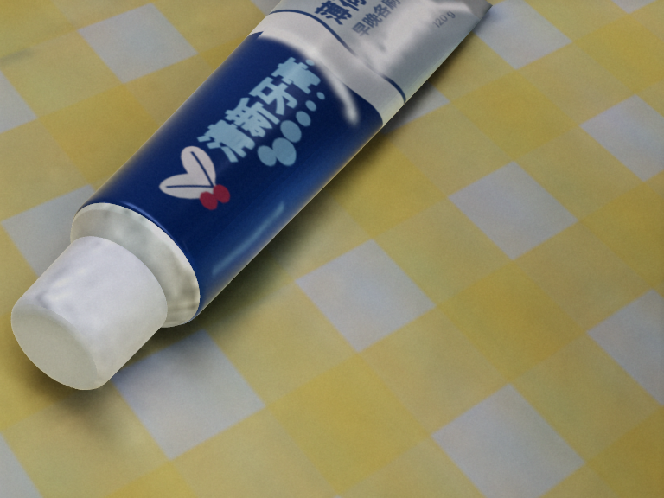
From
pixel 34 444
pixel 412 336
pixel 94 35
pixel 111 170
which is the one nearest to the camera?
pixel 34 444

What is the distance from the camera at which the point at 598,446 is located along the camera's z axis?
11.10 inches

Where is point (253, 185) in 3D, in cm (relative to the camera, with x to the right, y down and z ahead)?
(-1.9, -1.5, 28.2)

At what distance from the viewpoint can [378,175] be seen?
0.330m

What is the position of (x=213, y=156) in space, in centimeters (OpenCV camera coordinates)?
(-2.9, -2.2, 27.9)

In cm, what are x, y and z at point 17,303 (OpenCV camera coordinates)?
(-6.9, 1.2, 25.3)

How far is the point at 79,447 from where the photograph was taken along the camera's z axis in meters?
0.265

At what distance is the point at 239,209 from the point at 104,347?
1.95 inches

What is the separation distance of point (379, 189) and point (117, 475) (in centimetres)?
11.3

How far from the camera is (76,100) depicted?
1.093 feet

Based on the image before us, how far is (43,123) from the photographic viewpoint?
326mm

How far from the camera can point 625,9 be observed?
392mm

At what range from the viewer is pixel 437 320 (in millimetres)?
300

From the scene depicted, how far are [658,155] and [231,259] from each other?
146mm

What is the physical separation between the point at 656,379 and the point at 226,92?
0.133m

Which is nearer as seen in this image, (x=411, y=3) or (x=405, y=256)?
(x=405, y=256)

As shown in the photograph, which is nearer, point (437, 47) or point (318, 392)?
point (318, 392)

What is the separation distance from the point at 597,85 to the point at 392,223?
93 mm

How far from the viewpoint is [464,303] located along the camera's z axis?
305mm

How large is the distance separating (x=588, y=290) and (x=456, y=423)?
59mm

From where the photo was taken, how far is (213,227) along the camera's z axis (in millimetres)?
270

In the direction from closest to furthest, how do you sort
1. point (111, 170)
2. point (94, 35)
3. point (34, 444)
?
1. point (34, 444)
2. point (111, 170)
3. point (94, 35)

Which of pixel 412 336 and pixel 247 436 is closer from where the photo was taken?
pixel 247 436
